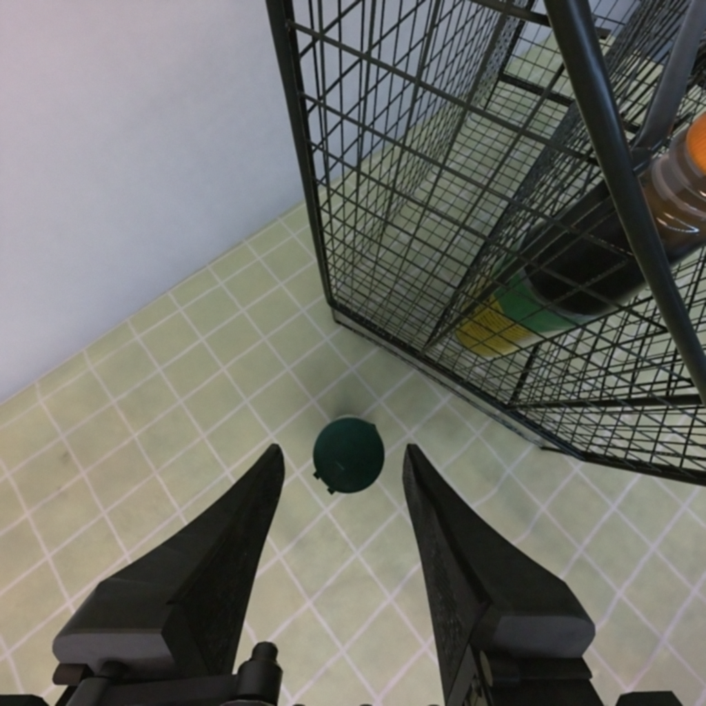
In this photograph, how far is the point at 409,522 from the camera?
0.198 m

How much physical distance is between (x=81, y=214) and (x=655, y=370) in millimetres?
500

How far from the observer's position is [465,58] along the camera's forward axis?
0.285 m

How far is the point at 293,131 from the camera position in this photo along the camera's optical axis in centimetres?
7.6

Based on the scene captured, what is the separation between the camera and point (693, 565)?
195 mm

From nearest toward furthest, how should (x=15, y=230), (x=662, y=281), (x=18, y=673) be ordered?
(x=662, y=281), (x=15, y=230), (x=18, y=673)

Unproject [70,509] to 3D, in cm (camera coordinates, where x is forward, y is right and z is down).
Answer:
(19.8, -23.5, 13.0)

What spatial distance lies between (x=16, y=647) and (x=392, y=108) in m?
0.582

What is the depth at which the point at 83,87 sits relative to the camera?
12.6 cm

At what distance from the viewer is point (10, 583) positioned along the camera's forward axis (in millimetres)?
185

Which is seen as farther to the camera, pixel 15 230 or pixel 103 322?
pixel 103 322

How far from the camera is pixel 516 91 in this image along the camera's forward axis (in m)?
0.327

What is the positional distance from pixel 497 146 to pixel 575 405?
0.349m

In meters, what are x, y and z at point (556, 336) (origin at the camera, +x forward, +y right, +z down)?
(0.087, 0.075, -0.006)

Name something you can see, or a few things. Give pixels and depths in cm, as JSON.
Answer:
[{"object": "black wire rack", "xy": [599, 117], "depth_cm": 4.0}]

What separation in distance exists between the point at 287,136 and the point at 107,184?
14.5 centimetres

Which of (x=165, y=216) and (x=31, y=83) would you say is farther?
(x=165, y=216)

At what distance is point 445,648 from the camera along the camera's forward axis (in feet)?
0.223
